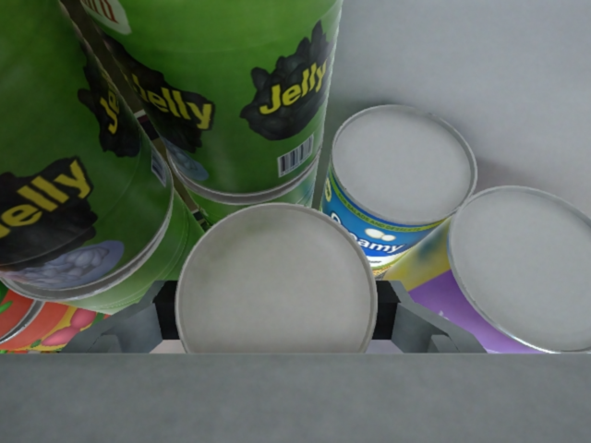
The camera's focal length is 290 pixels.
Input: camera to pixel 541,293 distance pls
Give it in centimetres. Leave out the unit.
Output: 12.5
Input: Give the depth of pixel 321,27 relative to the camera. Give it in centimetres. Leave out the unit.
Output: 8.6
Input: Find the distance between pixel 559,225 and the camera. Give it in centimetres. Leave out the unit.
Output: 13.8
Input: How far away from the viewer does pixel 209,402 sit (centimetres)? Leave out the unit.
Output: 6.1
